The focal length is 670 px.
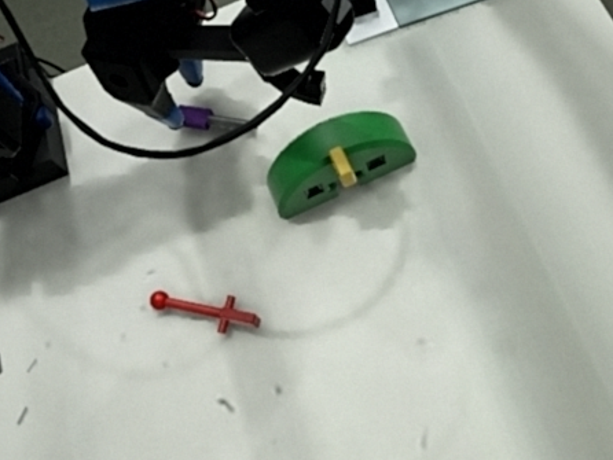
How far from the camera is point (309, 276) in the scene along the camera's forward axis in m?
0.38

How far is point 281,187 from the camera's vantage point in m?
0.38

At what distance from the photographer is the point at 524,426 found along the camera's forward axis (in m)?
0.33

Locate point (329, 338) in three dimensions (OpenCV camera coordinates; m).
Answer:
(0.012, 0.059, 0.365)

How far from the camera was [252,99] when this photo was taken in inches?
17.10

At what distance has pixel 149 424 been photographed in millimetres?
368

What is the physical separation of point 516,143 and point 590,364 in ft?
0.42

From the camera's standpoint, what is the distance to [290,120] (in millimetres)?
422

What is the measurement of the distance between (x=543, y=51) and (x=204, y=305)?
0.25m

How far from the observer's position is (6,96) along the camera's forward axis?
396 mm

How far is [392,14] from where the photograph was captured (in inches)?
16.97

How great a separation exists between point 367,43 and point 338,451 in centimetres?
25.0

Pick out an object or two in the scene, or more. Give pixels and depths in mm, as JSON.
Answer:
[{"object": "green half disc", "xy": [374, 139], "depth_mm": 361}, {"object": "red tapper", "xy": [232, 316], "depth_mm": 368}]

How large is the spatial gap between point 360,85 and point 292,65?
126mm

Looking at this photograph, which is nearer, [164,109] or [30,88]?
[164,109]

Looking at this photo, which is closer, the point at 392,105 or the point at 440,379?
the point at 440,379

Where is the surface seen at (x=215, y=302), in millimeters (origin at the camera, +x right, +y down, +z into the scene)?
(-53, 42, 387)

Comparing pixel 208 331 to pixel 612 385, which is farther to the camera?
pixel 208 331
